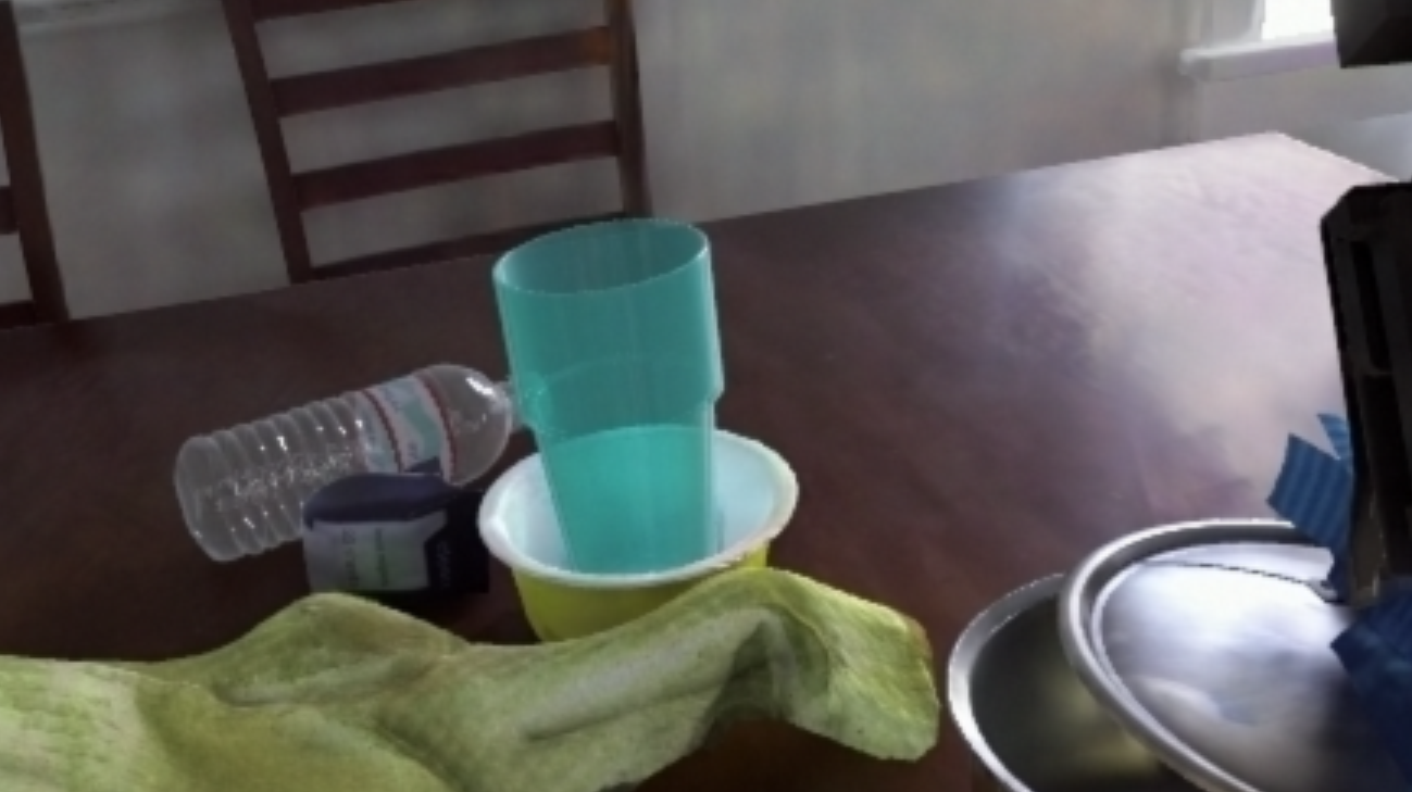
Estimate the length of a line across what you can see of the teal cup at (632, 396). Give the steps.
Physical size ≈ 8.3 cm
Edge pixels: (518, 409), (723, 386)
Apparent size = √((723 − 518)² + (409 − 386)²) = 206 px
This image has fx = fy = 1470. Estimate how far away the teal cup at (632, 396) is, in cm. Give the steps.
Distance from the camera = focal length × physical size / apparent size = 1470 × 8.3 / 206 = 59.2 cm
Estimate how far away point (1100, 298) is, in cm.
90.8
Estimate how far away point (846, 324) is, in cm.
91.4
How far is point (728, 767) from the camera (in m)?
0.555
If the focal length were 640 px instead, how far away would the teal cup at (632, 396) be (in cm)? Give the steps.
Distance from the camera = focal length × physical size / apparent size = 640 × 8.3 / 206 = 25.8 cm
